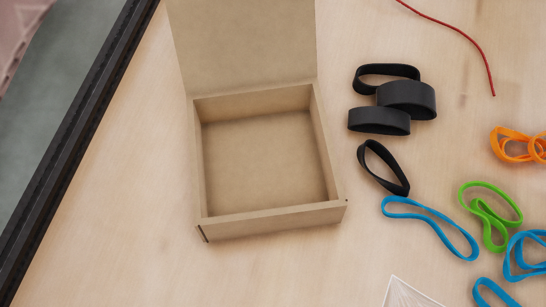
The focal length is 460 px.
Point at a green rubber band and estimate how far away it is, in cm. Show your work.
Position in the image: (478, 212)
Edges: (475, 180), (508, 237)
Size in pixels = √((508 − 475)² + (237 − 180)²) = 66 px
Physical size ≈ 4.7 cm
Depth = focal length × physical size ÷ size in pixels = 460 × 4.7 ÷ 66 = 32.8 cm
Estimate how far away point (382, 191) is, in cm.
36.0
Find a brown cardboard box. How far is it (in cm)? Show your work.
Position in the image: (244, 167)
Edges: (187, 121), (323, 103)
Size in pixels = √((323 − 187)² + (121 − 103)²) = 137 px
Physical size ≈ 10.3 cm
Depth = focal length × physical size ÷ size in pixels = 460 × 10.3 ÷ 137 = 34.6 cm
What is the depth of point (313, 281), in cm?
33.0
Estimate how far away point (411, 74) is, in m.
0.399
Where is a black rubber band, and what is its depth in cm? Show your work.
Position in the image: (385, 125)
Edges: (348, 117), (410, 123)
Size in pixels = √((410 − 348)² + (123 − 117)²) = 62 px
Physical size ≈ 5.1 cm
Depth = focal length × physical size ÷ size in pixels = 460 × 5.1 ÷ 62 = 37.8 cm
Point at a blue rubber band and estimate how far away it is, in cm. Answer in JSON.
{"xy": [524, 265], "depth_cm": 32.6}
